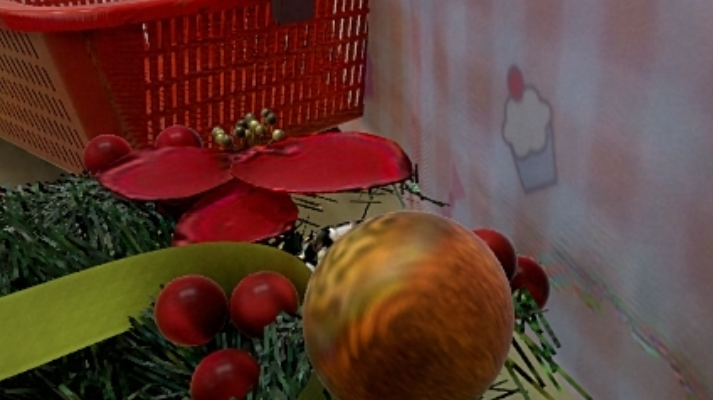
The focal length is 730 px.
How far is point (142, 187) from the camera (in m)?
0.218
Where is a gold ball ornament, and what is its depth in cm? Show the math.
Location: (406, 335)
Edge pixels: (302, 318), (514, 318)
Size in the image = 514 - 302 = 212 px
True size ≈ 3.6 cm
Distance from the camera = focal length * true size / size in the image = 730 * 3.6 / 212 = 12.4 cm
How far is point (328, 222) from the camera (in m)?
0.368
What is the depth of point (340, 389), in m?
0.121
